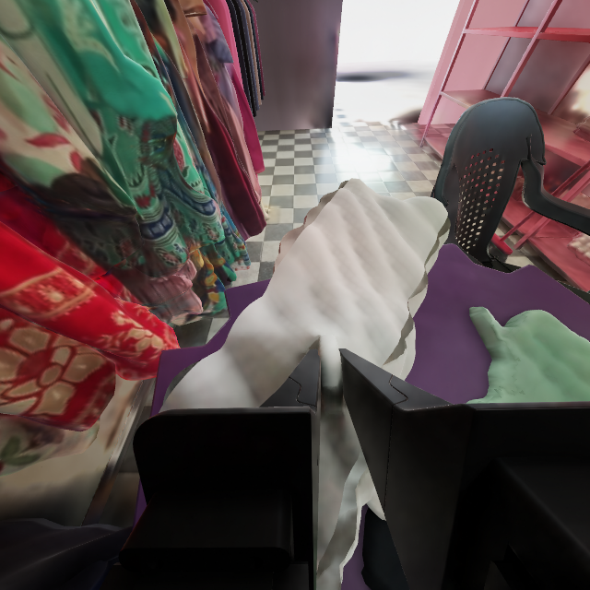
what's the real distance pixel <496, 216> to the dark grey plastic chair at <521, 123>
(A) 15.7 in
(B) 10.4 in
(B) 10.4 in
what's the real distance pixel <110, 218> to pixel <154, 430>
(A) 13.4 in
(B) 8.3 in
(A) 13.4 in
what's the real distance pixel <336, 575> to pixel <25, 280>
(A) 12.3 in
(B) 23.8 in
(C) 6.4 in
(A) 12.3 in
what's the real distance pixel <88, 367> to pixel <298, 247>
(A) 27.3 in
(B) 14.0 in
(B) 14.0 in
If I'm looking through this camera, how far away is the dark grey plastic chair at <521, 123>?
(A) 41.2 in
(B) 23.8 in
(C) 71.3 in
(B) 23.8 in
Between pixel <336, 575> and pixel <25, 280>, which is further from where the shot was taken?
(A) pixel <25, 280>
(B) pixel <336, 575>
(A) pixel <25, 280>
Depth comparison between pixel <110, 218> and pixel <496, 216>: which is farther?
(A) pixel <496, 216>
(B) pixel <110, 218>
(A) pixel <496, 216>
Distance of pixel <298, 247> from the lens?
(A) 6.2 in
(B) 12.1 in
(A) 6.2 in
